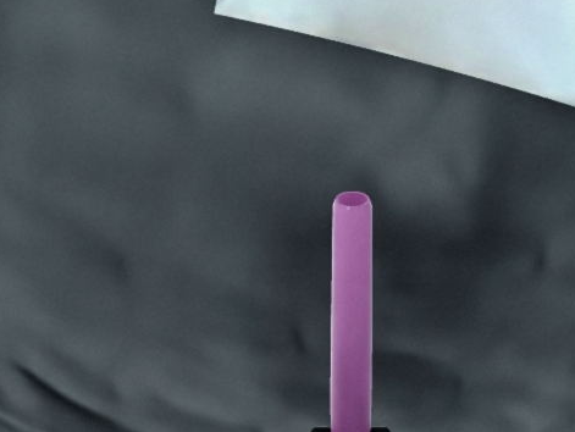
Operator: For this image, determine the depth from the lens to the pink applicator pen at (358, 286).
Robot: 8.8 cm.
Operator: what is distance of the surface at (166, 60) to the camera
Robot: 12.7 cm.
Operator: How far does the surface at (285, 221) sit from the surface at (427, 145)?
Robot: 3.8 cm.
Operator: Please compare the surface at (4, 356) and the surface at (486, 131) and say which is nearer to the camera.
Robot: The surface at (486, 131).
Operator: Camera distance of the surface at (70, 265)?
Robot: 15.2 cm.
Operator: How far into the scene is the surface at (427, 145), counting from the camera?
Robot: 13.3 cm.
